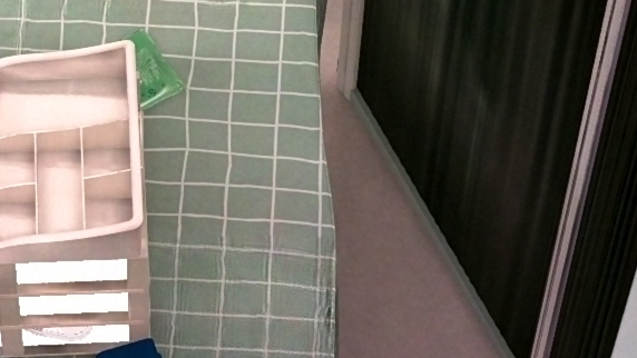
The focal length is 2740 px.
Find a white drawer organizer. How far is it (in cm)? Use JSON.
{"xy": [67, 235], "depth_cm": 257.1}
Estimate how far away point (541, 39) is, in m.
3.053
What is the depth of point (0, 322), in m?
2.694
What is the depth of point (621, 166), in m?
2.689
